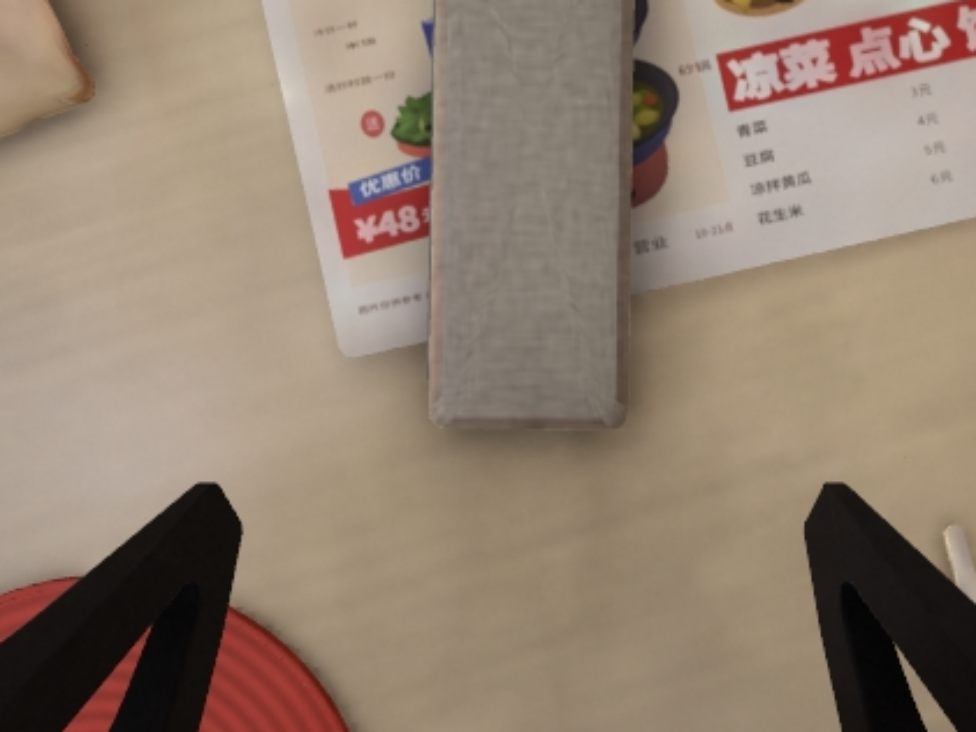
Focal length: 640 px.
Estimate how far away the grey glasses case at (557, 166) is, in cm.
18.5
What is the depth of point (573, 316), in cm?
18.4
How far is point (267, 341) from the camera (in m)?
0.21
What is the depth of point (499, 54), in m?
0.18
